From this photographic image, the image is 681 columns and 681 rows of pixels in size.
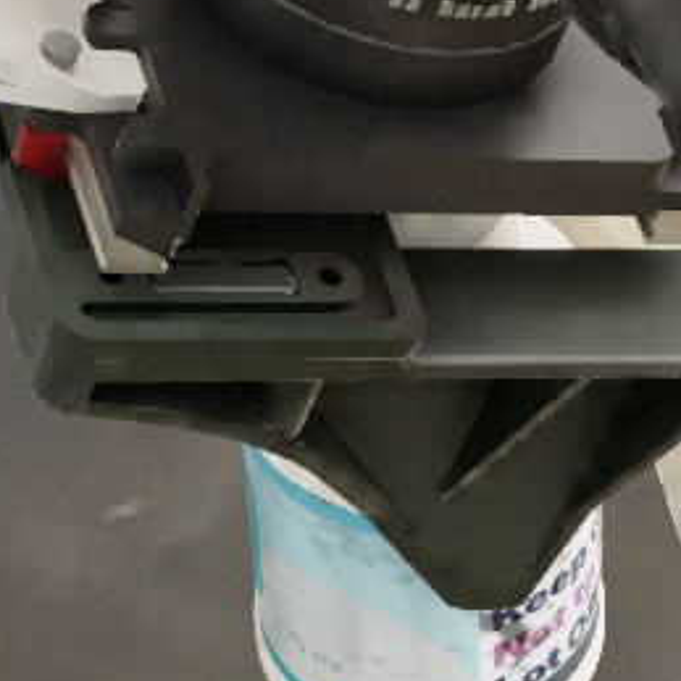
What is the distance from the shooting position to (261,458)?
0.664 m

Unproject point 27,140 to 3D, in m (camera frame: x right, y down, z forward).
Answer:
(-0.040, -0.025, 0.576)

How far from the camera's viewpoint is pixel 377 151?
1.885ft

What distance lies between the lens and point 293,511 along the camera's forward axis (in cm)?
66.4

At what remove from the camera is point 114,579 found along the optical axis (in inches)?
31.25

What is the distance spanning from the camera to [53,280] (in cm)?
56.7

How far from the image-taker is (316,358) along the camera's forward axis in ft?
1.895

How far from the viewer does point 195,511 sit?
31.58 inches

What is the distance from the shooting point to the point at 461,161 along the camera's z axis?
57.9 cm

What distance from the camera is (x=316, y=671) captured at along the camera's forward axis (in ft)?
2.274

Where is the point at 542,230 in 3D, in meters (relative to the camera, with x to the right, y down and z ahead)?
(0.030, -0.016, 0.667)

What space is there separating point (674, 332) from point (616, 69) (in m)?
0.036

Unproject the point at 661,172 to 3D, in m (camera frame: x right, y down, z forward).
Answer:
(0.042, -0.022, 0.593)
